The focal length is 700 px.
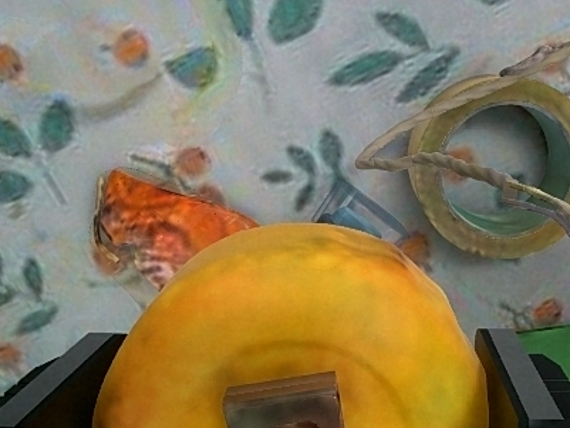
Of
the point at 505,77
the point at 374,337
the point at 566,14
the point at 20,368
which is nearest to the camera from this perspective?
the point at 374,337

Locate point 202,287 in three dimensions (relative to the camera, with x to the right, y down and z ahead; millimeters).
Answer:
(-13, 12, 116)

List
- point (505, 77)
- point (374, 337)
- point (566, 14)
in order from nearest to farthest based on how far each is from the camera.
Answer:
point (374, 337), point (505, 77), point (566, 14)

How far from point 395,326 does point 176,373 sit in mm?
36

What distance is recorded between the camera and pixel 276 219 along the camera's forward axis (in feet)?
1.495

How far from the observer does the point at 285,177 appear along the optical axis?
0.449 m

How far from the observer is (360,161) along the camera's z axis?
1.137 feet

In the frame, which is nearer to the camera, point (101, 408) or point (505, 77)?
point (101, 408)

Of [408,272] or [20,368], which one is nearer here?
[408,272]

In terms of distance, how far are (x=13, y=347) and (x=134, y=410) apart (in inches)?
16.08

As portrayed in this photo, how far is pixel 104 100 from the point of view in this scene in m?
0.448

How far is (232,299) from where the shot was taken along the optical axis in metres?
0.114

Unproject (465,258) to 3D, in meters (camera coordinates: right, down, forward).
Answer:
(0.118, 0.029, 0.451)

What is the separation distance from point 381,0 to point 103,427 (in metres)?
0.351

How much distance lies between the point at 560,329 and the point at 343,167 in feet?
0.591

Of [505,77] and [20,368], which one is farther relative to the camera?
[20,368]

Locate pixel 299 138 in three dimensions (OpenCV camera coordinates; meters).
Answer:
(0.009, -0.048, 0.442)

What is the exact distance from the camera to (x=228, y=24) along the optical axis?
16.93 inches

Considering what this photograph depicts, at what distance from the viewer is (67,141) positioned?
17.94 inches

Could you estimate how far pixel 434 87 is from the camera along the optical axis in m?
0.428

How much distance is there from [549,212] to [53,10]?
1.168ft

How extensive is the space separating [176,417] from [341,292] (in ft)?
0.110

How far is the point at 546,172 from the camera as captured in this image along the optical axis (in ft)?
1.412
